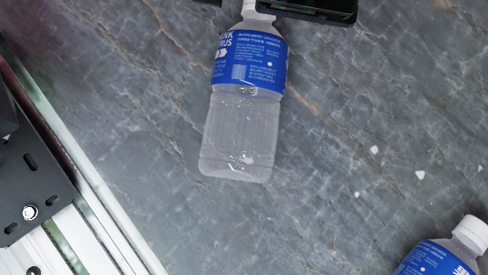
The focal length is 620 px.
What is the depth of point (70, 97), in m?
0.534
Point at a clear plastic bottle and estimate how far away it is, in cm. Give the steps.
Location: (241, 139)
Edges: (212, 90), (280, 100)
Size in pixels = √((280 - 212)² + (100 - 90)²) = 69 px
True size ≈ 5.7 cm
Depth = focal length · true size / size in pixels = 620 · 5.7 / 69 = 51.2 cm
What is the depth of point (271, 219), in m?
0.543
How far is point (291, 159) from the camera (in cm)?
55.6
